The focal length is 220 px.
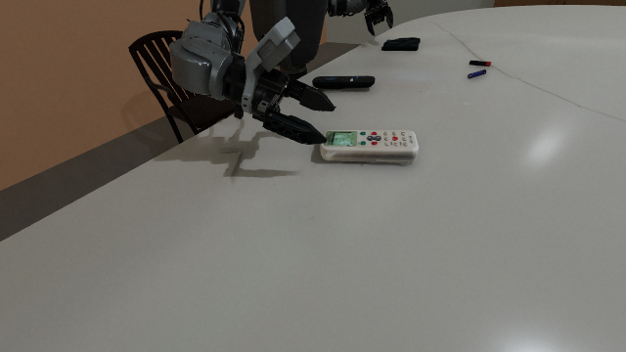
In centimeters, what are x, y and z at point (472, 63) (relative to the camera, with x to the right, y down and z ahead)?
(38.2, -27.0, 53.4)

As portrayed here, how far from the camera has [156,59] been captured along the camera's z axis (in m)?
1.385

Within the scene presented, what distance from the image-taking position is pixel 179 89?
1.501m

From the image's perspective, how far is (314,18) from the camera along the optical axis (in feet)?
1.908

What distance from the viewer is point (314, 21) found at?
0.588 m

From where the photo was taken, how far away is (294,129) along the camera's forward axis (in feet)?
0.847

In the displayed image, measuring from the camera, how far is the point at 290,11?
522 mm

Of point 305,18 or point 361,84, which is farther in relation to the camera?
point 305,18

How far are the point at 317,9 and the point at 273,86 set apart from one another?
444 millimetres

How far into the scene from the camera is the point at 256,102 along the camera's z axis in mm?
276

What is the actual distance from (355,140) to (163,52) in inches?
64.88

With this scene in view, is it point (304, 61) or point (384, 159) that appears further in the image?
point (304, 61)

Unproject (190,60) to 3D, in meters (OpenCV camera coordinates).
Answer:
(-0.139, -0.132, 0.254)

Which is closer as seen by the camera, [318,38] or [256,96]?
[256,96]

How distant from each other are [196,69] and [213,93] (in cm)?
3.0

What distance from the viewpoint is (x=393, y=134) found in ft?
1.034

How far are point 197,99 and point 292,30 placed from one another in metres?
1.539
